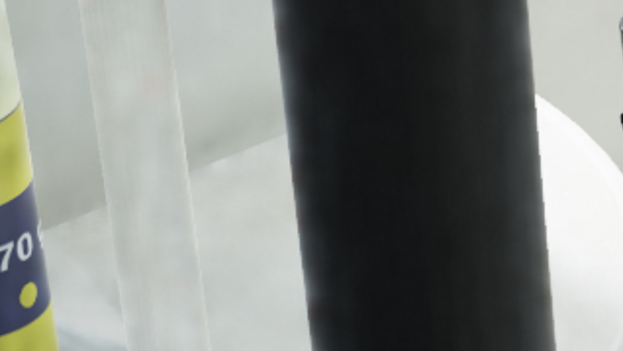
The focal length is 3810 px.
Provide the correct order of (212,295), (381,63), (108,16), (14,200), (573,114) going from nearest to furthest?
1. (381,63)
2. (108,16)
3. (14,200)
4. (212,295)
5. (573,114)

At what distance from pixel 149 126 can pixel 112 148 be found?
0.049 feet

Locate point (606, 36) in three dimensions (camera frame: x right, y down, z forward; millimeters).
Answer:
(177, -83, 2278)

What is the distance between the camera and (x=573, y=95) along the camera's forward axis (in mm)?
2277

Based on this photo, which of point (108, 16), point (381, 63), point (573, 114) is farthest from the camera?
point (573, 114)

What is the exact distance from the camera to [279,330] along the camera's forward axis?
1371mm

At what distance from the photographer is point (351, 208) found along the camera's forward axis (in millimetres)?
474

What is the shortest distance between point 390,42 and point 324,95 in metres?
0.012

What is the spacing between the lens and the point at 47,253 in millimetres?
1444

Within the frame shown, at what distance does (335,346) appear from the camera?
19.17 inches

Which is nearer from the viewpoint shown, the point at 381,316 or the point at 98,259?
the point at 381,316

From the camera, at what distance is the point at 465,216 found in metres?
0.473

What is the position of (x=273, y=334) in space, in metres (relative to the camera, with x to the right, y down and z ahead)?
(-0.014, 0.057, 1.368)

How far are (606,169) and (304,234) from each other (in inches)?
38.60

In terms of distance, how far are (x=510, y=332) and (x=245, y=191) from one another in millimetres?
993

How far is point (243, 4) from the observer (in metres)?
1.486

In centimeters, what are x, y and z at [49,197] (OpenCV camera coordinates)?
(-10.0, 0.8, 145.9)

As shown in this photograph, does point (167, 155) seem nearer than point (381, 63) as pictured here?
No

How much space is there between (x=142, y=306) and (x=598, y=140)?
42.70 inches

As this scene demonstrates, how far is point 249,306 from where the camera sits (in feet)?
4.557

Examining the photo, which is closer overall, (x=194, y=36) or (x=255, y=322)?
(x=255, y=322)

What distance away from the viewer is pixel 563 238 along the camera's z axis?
1413 millimetres
